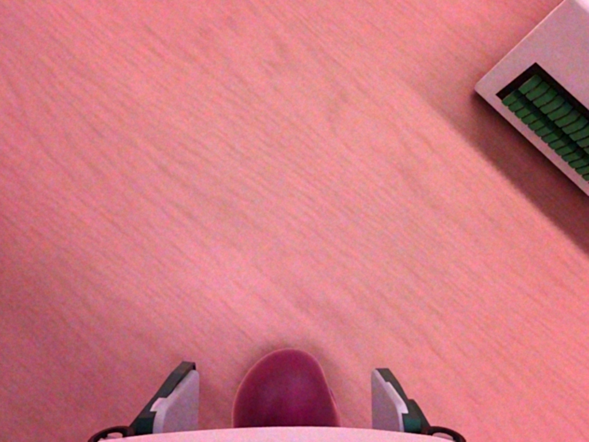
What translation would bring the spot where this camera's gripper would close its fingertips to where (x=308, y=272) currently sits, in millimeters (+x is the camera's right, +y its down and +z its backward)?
(13, -52, -42)

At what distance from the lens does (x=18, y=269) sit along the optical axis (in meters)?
0.187

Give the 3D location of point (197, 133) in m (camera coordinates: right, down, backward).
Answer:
(-0.061, -0.055, -0.196)

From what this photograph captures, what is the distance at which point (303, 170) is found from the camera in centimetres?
19.3

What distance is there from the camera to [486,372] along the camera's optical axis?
7.07 inches

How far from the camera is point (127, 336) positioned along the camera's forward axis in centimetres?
18.3

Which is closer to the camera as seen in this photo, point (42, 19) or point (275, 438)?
point (275, 438)

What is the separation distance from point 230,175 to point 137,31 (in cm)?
11.5

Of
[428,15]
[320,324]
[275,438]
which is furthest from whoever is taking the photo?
[428,15]

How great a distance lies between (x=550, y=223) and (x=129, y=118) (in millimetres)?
268

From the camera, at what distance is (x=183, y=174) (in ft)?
0.633

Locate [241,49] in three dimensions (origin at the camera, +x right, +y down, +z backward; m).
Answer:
(-0.034, -0.111, -0.202)

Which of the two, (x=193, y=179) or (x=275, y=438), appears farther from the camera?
(x=193, y=179)

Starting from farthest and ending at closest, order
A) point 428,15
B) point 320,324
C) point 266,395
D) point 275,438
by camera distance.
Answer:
point 428,15
point 320,324
point 266,395
point 275,438

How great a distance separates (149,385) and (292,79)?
203 millimetres

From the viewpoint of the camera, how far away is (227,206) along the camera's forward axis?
0.191m

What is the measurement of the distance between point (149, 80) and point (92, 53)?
0.043m

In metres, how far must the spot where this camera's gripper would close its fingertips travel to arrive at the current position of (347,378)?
0.050

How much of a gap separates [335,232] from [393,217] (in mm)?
37

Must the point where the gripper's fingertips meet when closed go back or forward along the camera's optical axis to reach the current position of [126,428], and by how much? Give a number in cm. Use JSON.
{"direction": "back", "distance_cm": 4.8}

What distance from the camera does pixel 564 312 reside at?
0.601ft

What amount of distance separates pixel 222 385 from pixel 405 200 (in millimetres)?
153

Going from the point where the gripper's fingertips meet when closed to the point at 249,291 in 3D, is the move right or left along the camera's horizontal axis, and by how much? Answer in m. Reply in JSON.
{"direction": "left", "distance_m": 0.022}

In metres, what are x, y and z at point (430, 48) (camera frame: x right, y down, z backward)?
(0.088, -0.112, -0.201)

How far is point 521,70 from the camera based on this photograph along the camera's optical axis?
161 mm

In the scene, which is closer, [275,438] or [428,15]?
[275,438]

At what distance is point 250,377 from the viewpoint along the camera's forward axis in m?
0.148
